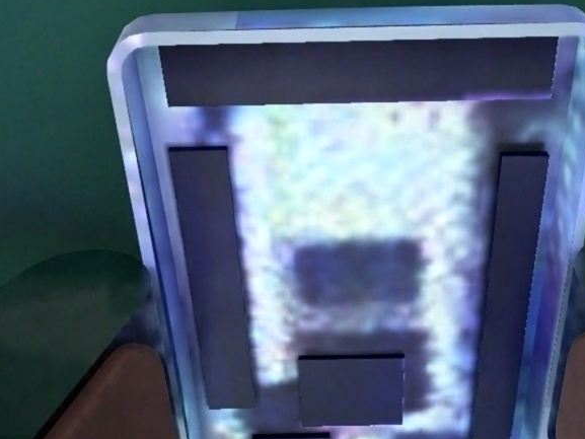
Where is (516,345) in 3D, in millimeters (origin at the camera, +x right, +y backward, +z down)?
(38, -133, 21)

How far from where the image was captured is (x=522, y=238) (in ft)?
0.397

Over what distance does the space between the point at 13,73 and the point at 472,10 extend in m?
0.119

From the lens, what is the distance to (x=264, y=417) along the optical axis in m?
0.145

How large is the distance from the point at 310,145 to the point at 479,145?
0.024 meters

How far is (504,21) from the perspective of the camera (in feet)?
0.317

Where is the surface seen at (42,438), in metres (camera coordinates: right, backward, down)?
(-0.028, -0.091, 0.025)

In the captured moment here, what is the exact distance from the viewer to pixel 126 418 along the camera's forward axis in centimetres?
10.4

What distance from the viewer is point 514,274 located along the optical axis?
12.5cm

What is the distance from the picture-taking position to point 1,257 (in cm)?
21.0

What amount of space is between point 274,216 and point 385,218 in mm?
17

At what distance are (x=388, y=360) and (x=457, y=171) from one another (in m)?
0.037

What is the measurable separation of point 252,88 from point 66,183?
0.103m

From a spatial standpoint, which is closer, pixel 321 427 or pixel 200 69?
pixel 200 69

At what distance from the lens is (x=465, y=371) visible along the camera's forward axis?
13.8 cm

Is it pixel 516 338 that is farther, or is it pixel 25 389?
pixel 516 338

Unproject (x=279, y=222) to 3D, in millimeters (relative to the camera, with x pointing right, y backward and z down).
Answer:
(-2, -122, 0)

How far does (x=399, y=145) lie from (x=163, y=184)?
0.035 metres

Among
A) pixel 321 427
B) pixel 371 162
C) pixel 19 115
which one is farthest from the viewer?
pixel 19 115

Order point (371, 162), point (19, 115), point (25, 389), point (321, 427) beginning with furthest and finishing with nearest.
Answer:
1. point (19, 115)
2. point (321, 427)
3. point (371, 162)
4. point (25, 389)

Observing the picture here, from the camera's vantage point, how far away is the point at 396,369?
0.137 metres

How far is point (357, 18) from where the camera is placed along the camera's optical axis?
0.099 m

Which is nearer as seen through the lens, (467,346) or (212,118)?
(212,118)
